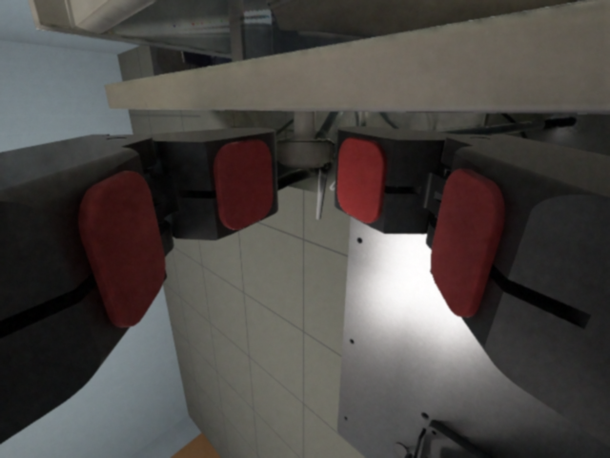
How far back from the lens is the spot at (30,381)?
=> Approximately 52 mm.
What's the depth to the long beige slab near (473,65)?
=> Roughly 53 mm from the viewpoint.
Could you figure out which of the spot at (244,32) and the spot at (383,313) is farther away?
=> I'd go with the spot at (383,313).
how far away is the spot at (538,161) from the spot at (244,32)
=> It's about 212 mm.
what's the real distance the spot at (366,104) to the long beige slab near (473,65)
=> My estimate is 23 mm.
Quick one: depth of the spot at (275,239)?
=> About 1295 mm.
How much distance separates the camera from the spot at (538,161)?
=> It's 66 mm away.
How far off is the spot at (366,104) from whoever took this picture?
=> 69 mm, roughly.
